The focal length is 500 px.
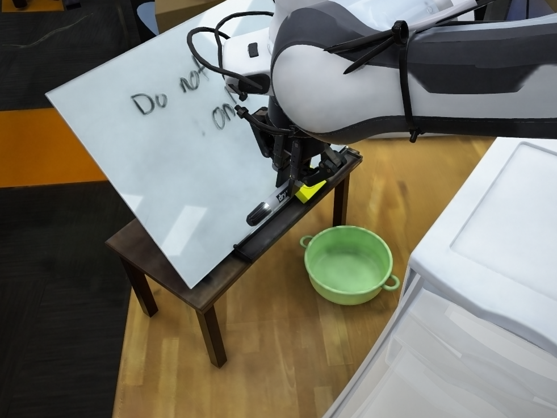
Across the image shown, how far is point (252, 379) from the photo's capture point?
0.79m

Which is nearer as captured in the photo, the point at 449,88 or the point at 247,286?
the point at 449,88

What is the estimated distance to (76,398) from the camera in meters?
1.52

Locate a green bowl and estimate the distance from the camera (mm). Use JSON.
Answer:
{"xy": [348, 274], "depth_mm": 918}

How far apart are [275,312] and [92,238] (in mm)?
1329

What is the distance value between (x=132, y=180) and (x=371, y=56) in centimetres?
41.3

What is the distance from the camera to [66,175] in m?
2.25

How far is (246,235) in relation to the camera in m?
0.72

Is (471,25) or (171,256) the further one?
(171,256)

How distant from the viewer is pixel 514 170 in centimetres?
65.5

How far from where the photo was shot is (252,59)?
0.48 m

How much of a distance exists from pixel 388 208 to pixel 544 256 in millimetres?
488

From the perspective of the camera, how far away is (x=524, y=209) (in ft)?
1.99

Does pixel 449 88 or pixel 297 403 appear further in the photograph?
pixel 297 403

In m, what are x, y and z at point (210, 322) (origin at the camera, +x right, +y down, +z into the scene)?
(-0.096, 0.162, 0.707)

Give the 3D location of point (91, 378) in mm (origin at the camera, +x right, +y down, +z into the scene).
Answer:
(-590, 534, 1561)

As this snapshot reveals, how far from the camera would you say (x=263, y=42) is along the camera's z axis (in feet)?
1.60

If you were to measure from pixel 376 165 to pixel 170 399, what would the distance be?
66.2 centimetres
